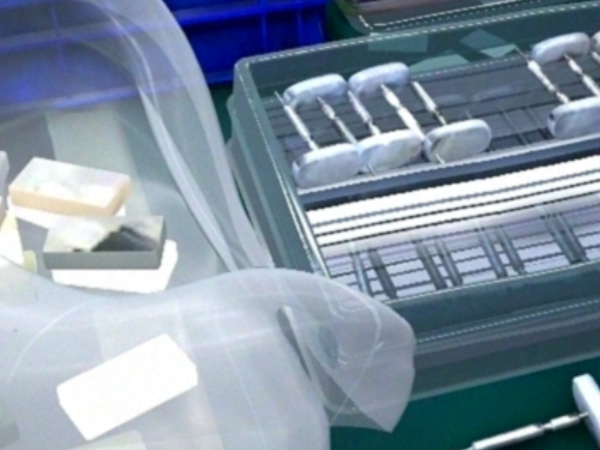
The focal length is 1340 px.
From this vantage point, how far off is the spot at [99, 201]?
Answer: 70.9 cm
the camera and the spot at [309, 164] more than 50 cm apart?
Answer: Yep
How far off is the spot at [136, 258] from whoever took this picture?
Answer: 68.0 cm
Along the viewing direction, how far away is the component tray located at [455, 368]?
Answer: 63.0 cm
